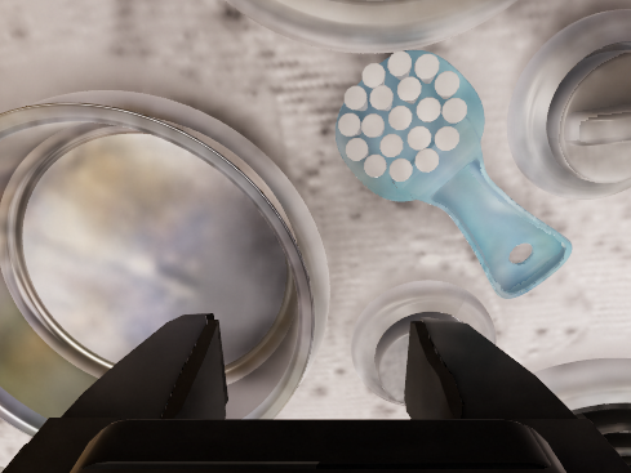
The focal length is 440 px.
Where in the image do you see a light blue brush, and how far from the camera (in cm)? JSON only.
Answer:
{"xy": [405, 116], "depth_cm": 11.0}

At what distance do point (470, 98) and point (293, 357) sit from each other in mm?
82

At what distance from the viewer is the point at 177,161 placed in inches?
4.72

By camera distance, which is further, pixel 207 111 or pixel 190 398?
pixel 207 111

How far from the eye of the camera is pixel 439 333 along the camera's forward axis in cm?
8.4

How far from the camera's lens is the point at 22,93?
134mm

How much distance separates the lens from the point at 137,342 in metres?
0.140

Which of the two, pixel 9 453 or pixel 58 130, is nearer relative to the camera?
pixel 58 130

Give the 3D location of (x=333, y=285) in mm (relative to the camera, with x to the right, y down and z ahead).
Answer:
(6, 18, 155)

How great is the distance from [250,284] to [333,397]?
70 millimetres

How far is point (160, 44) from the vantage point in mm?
130

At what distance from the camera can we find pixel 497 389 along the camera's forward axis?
0.066m

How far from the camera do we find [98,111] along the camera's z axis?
88 mm

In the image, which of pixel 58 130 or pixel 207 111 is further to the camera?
pixel 207 111

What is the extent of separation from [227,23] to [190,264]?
0.230 ft

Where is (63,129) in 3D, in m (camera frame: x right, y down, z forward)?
(-0.064, -0.027, 0.113)

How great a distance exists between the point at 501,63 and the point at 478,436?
13.1 centimetres

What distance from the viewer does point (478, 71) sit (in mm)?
131
